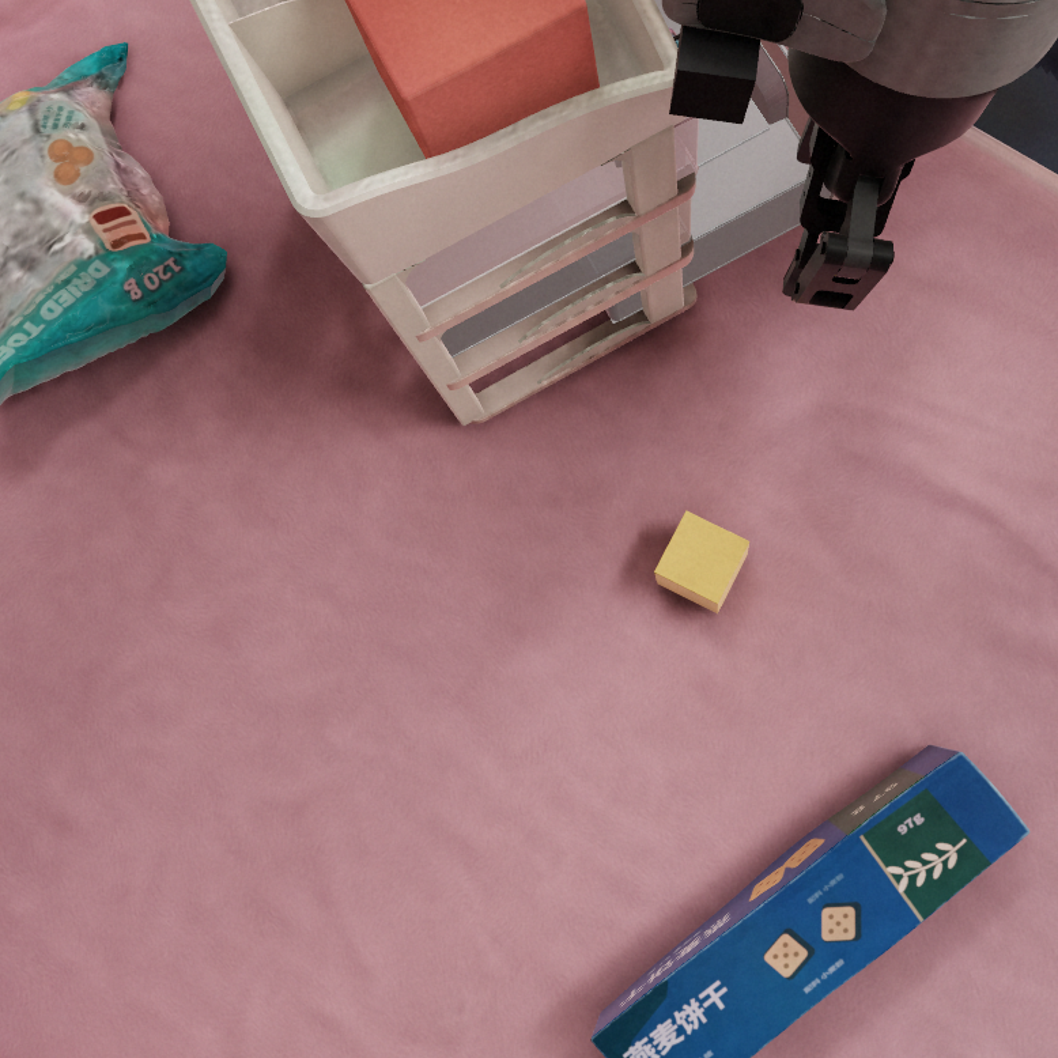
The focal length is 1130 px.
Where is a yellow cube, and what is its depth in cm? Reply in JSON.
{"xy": [696, 573], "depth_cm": 55.7}
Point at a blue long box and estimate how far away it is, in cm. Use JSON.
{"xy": [745, 993], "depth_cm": 49.8}
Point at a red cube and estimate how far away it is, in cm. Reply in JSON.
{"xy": [467, 19], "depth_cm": 37.9}
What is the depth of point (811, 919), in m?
0.50
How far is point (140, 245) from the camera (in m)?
0.64
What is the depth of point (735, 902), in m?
0.54
